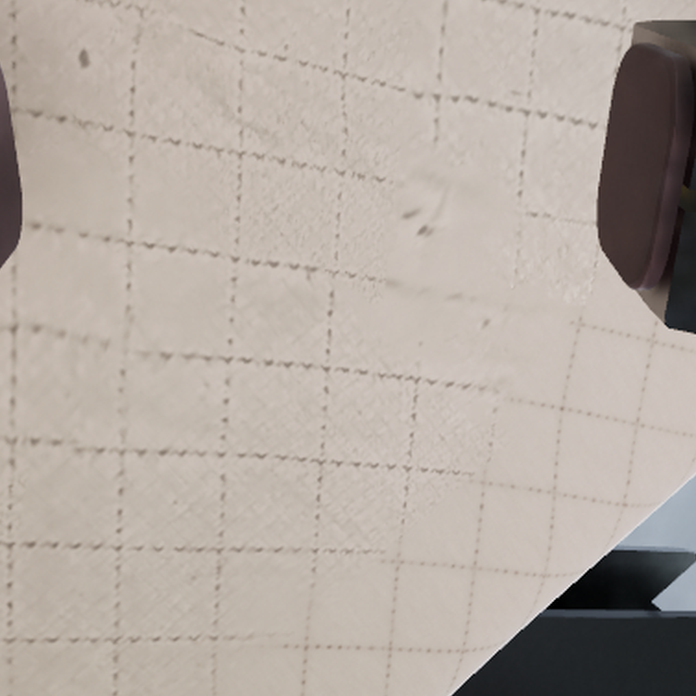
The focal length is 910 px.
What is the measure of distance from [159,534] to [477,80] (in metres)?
0.191

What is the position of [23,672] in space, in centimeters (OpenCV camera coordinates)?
(-10.9, 10.9, 29.5)

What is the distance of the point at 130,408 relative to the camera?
29.6 centimetres

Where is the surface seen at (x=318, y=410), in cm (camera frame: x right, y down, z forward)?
(-1.1, 2.3, 32.2)

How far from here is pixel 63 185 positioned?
28.1 cm

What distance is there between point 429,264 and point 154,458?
0.119m

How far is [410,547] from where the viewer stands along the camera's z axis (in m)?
0.344

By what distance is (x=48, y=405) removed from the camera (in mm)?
287

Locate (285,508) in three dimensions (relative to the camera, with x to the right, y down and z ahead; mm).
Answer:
(-23, 58, 322)

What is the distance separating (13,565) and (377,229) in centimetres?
16.7

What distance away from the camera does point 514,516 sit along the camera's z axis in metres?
0.360

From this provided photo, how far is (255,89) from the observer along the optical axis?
0.976ft

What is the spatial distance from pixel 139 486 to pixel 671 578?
57.2cm

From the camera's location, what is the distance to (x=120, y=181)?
28.7cm

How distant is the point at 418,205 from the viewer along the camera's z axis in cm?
32.3

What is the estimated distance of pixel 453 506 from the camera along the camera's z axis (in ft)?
1.144
